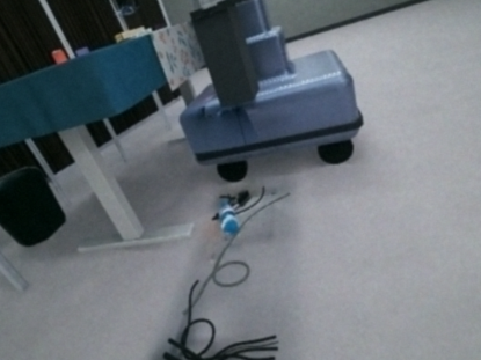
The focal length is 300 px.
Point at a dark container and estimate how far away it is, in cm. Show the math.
Location: (28, 214)
Edge pixels: (3, 176), (40, 241)
Apparent size = sqrt((40 - 3)**2 + (241 - 176)**2) = 75 px
Real size ~ 36.8 cm
Depth = focal length * real size / apparent size = 300 * 36.8 / 75 = 147.2 cm
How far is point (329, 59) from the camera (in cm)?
134.5
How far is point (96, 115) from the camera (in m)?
0.821
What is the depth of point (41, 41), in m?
1.770
